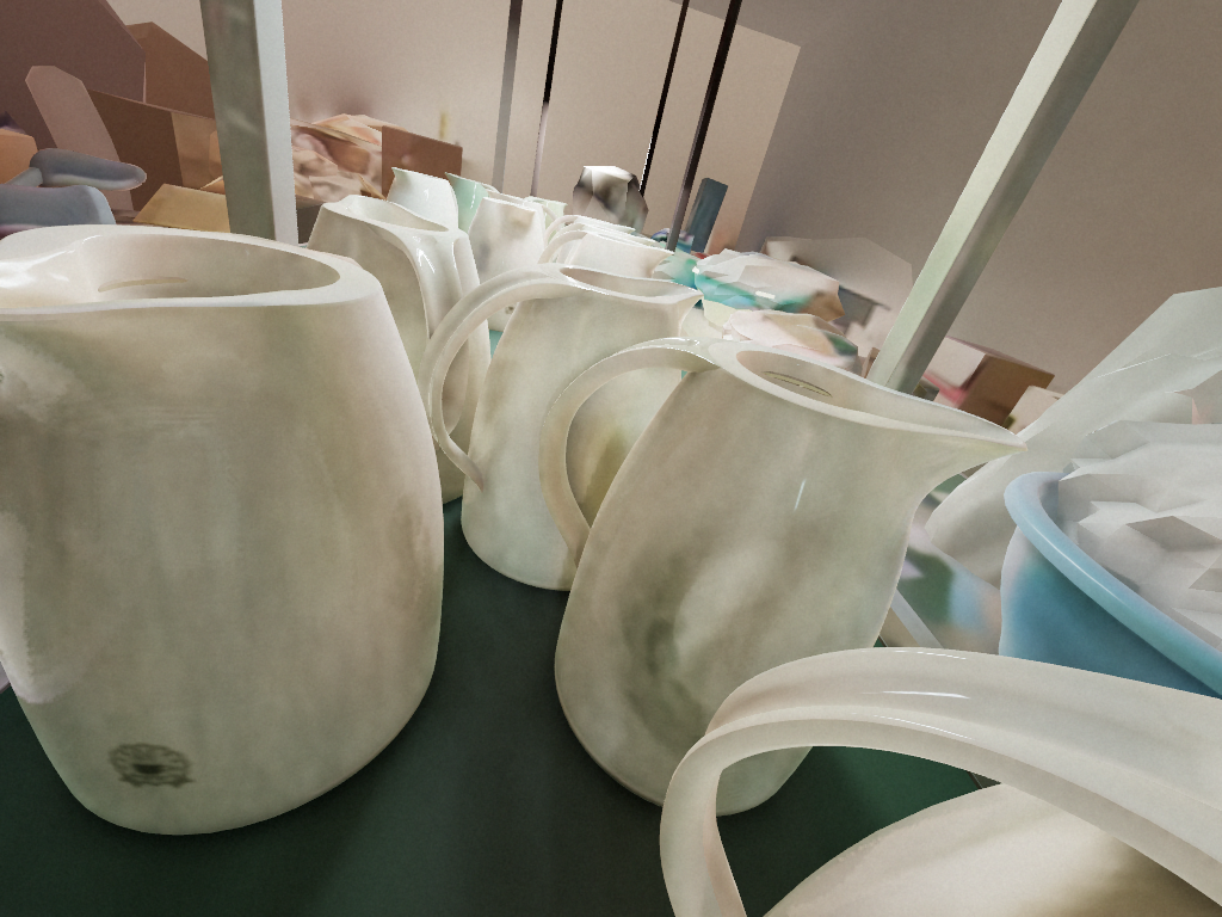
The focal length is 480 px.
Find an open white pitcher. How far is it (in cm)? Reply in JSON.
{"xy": [739, 588], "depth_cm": 17.2}
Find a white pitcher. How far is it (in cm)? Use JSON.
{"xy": [190, 492], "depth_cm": 12.5}
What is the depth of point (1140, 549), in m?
0.291
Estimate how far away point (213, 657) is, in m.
0.141
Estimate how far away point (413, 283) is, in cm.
30.0
